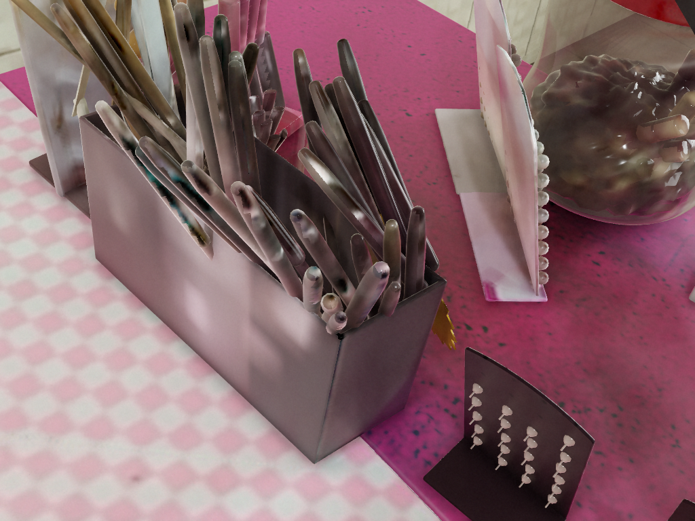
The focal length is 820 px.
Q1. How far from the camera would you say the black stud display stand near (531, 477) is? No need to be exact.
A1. 37cm

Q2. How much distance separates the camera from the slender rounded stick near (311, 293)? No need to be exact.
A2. 28cm

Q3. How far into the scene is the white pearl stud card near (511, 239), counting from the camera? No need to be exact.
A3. 51cm

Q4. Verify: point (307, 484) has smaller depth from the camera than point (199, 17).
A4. no

